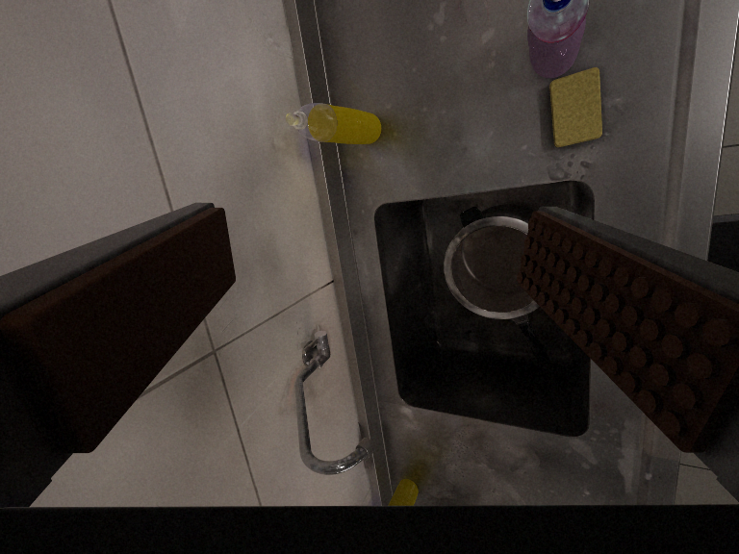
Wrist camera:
Compute the depth of the pink-purple liquid bottle at (553, 37) in camera coordinates. Give it in millimetres. Spell it out. Three hundred sixty millimetres.
Quick sanity check: is the chrome wall tap spout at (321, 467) closer than 600 millimetres to the end effector tips? Yes.
How far does the hand need to go straight ahead to be even with the yellow detergent bottle at (326, 119) in millimetres? Spell it out. Four hundred forty-four millimetres.
How much should the claw move across and up or down to aim at the pink-purple liquid bottle at (553, 37) in millimetres? Spell it out. Two hundred millimetres right, one hundred sixteen millimetres up.
How much reach is still needed along the approach axis to get level with the surface at (288, 120) in millimetres? Spell it out. Four hundred ten millimetres.
What lateral offset separates the yellow detergent bottle at (326, 119) from the gripper's fingertips in millimetres? Spell it out. Fifty-nine millimetres left.
